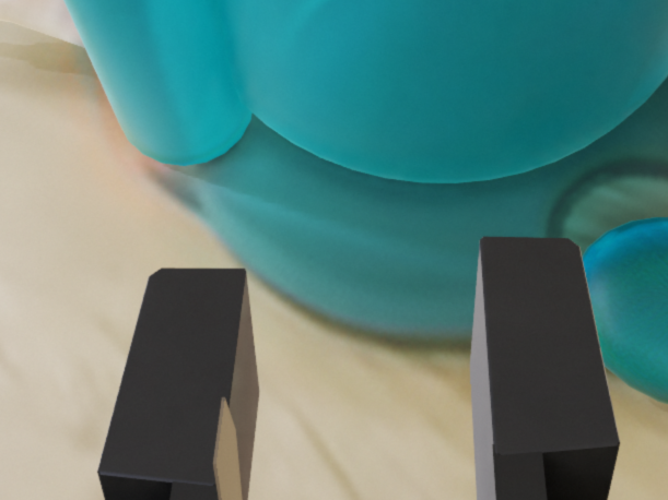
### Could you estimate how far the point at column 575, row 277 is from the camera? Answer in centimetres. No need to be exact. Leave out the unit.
9

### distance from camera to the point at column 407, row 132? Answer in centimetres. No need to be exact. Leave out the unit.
21

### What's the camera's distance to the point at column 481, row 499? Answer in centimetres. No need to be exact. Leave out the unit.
9

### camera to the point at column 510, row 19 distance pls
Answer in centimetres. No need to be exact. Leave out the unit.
18

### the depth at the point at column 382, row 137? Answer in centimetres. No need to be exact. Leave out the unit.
22

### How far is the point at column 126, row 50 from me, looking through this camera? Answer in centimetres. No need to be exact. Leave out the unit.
20

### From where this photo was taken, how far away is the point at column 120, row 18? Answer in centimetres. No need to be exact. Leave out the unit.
19

